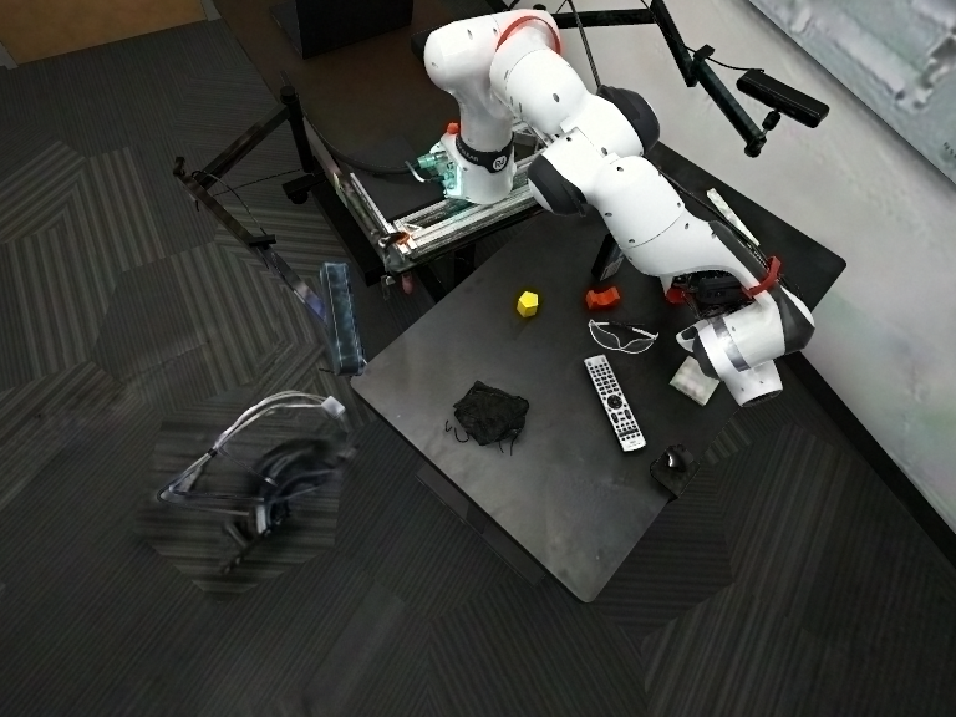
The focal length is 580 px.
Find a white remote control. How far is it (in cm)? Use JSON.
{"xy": [609, 402], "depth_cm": 112.9}
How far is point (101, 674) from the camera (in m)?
1.62
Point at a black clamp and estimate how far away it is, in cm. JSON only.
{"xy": [679, 462], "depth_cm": 100.8}
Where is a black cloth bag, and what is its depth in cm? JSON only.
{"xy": [494, 410], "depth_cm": 109.5}
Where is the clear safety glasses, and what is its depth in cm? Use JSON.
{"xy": [636, 344], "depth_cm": 118.0}
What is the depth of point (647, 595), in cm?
178.2
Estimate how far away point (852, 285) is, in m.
1.79
